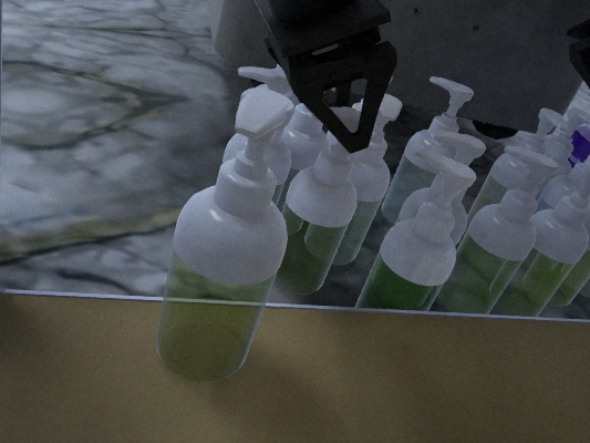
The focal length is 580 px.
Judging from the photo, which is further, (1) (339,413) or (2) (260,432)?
(1) (339,413)

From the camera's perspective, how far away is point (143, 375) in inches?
12.02

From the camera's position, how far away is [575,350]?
1.410 feet

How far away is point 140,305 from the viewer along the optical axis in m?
0.35

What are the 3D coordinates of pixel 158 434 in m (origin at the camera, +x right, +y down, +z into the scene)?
(-0.065, 0.102, 0.280)

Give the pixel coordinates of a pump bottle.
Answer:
[210, 274]

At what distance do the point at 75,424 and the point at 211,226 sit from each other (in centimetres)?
11.3

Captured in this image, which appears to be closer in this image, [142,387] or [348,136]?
[142,387]

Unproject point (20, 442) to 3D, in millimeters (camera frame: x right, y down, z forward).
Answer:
(-120, 97, 259)

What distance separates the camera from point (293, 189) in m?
0.44

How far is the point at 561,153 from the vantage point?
2.033 ft

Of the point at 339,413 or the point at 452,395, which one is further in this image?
the point at 452,395

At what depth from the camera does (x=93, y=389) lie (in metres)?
0.29

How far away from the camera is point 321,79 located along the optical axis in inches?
13.67

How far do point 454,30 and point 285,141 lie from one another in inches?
12.60

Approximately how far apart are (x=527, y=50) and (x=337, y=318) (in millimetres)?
505

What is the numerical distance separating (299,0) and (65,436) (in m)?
0.26

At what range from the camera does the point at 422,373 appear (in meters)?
0.36
